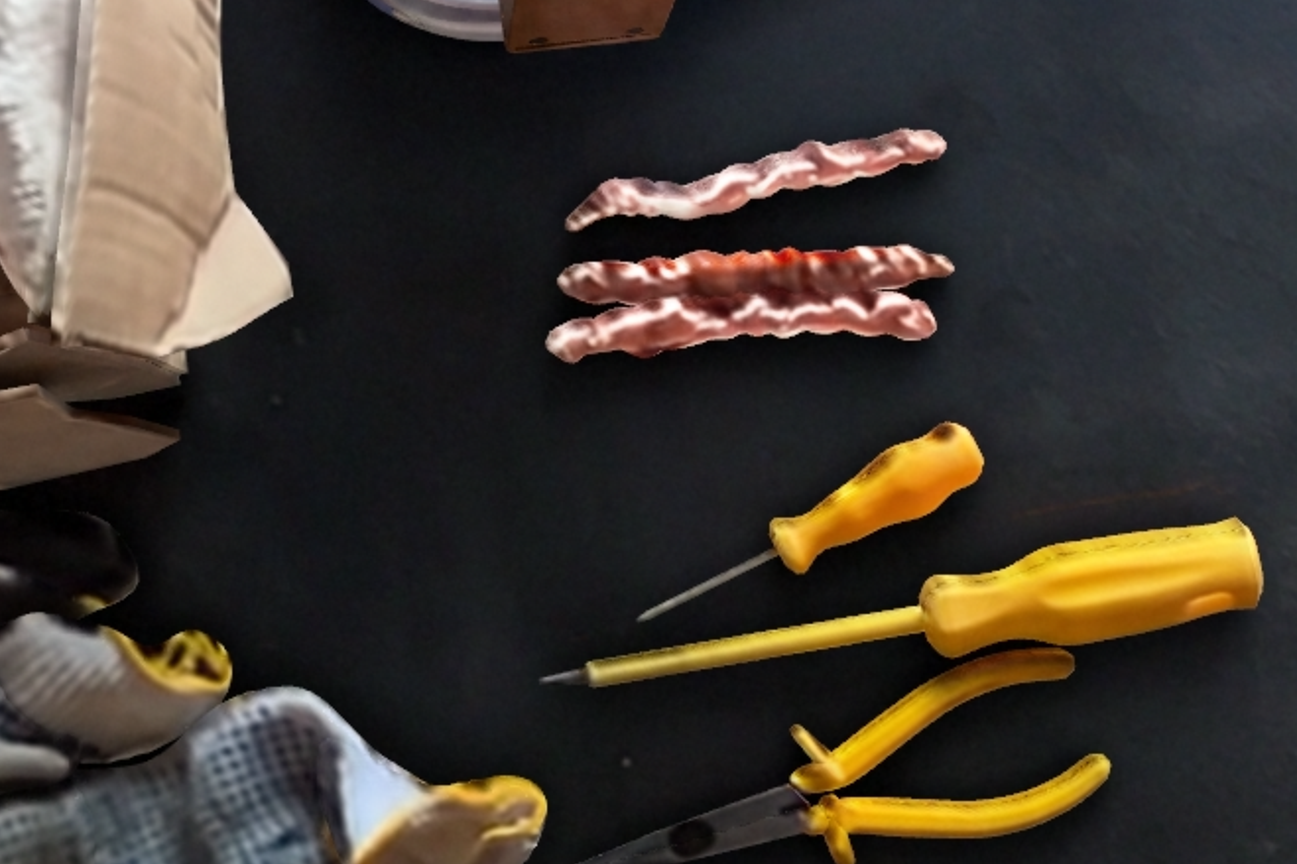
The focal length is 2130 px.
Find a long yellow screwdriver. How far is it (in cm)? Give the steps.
Position in the image: (1057, 589)
Opposite edges: (586, 665), (1261, 565)
Apparent size = √((1261 - 586)² + (665 - 565)²) = 682 px
Real size ≈ 22.3 cm
Distance = focal length × real size / apparent size = 2130 × 22.3 / 682 = 69.6 cm
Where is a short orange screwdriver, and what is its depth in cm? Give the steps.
Position in the image: (894, 498)
Opposite edges: (641, 614), (978, 446)
Apparent size = √((978 - 641)² + (614 - 446)²) = 377 px
Real size ≈ 12.5 cm
Distance = focal length × real size / apparent size = 2130 × 12.5 / 377 = 70.6 cm
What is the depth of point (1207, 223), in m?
0.74
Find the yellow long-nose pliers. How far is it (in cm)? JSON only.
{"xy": [650, 849], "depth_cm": 69.3}
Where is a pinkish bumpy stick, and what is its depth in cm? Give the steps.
Position in the image: (650, 331)
Opposite edges: (549, 334), (928, 309)
Apparent size = √((928 - 549)² + (334 - 309)²) = 380 px
Real size ≈ 12.9 cm
Distance = focal length × real size / apparent size = 2130 × 12.9 / 380 = 72.3 cm
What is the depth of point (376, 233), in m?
0.74
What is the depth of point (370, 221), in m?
0.74
